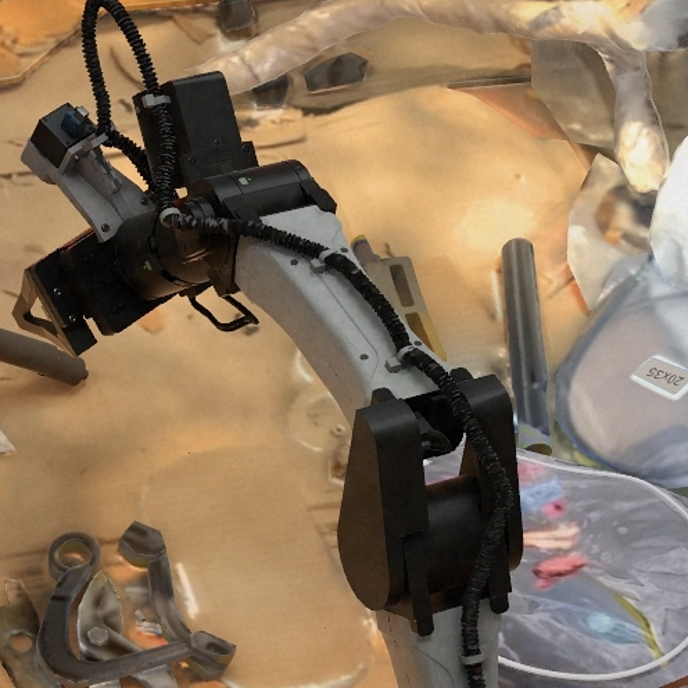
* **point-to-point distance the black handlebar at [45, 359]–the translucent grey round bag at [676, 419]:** 0.5 metres.
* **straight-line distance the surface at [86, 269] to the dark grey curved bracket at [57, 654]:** 0.3 metres.
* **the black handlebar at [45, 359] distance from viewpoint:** 2.2 metres.
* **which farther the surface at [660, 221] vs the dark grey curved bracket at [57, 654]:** The surface at [660, 221].
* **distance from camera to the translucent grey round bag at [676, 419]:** 2.3 metres.
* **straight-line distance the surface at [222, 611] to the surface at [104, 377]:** 0.2 metres.
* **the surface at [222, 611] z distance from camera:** 2.1 metres.
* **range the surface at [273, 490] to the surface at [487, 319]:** 0.3 metres.
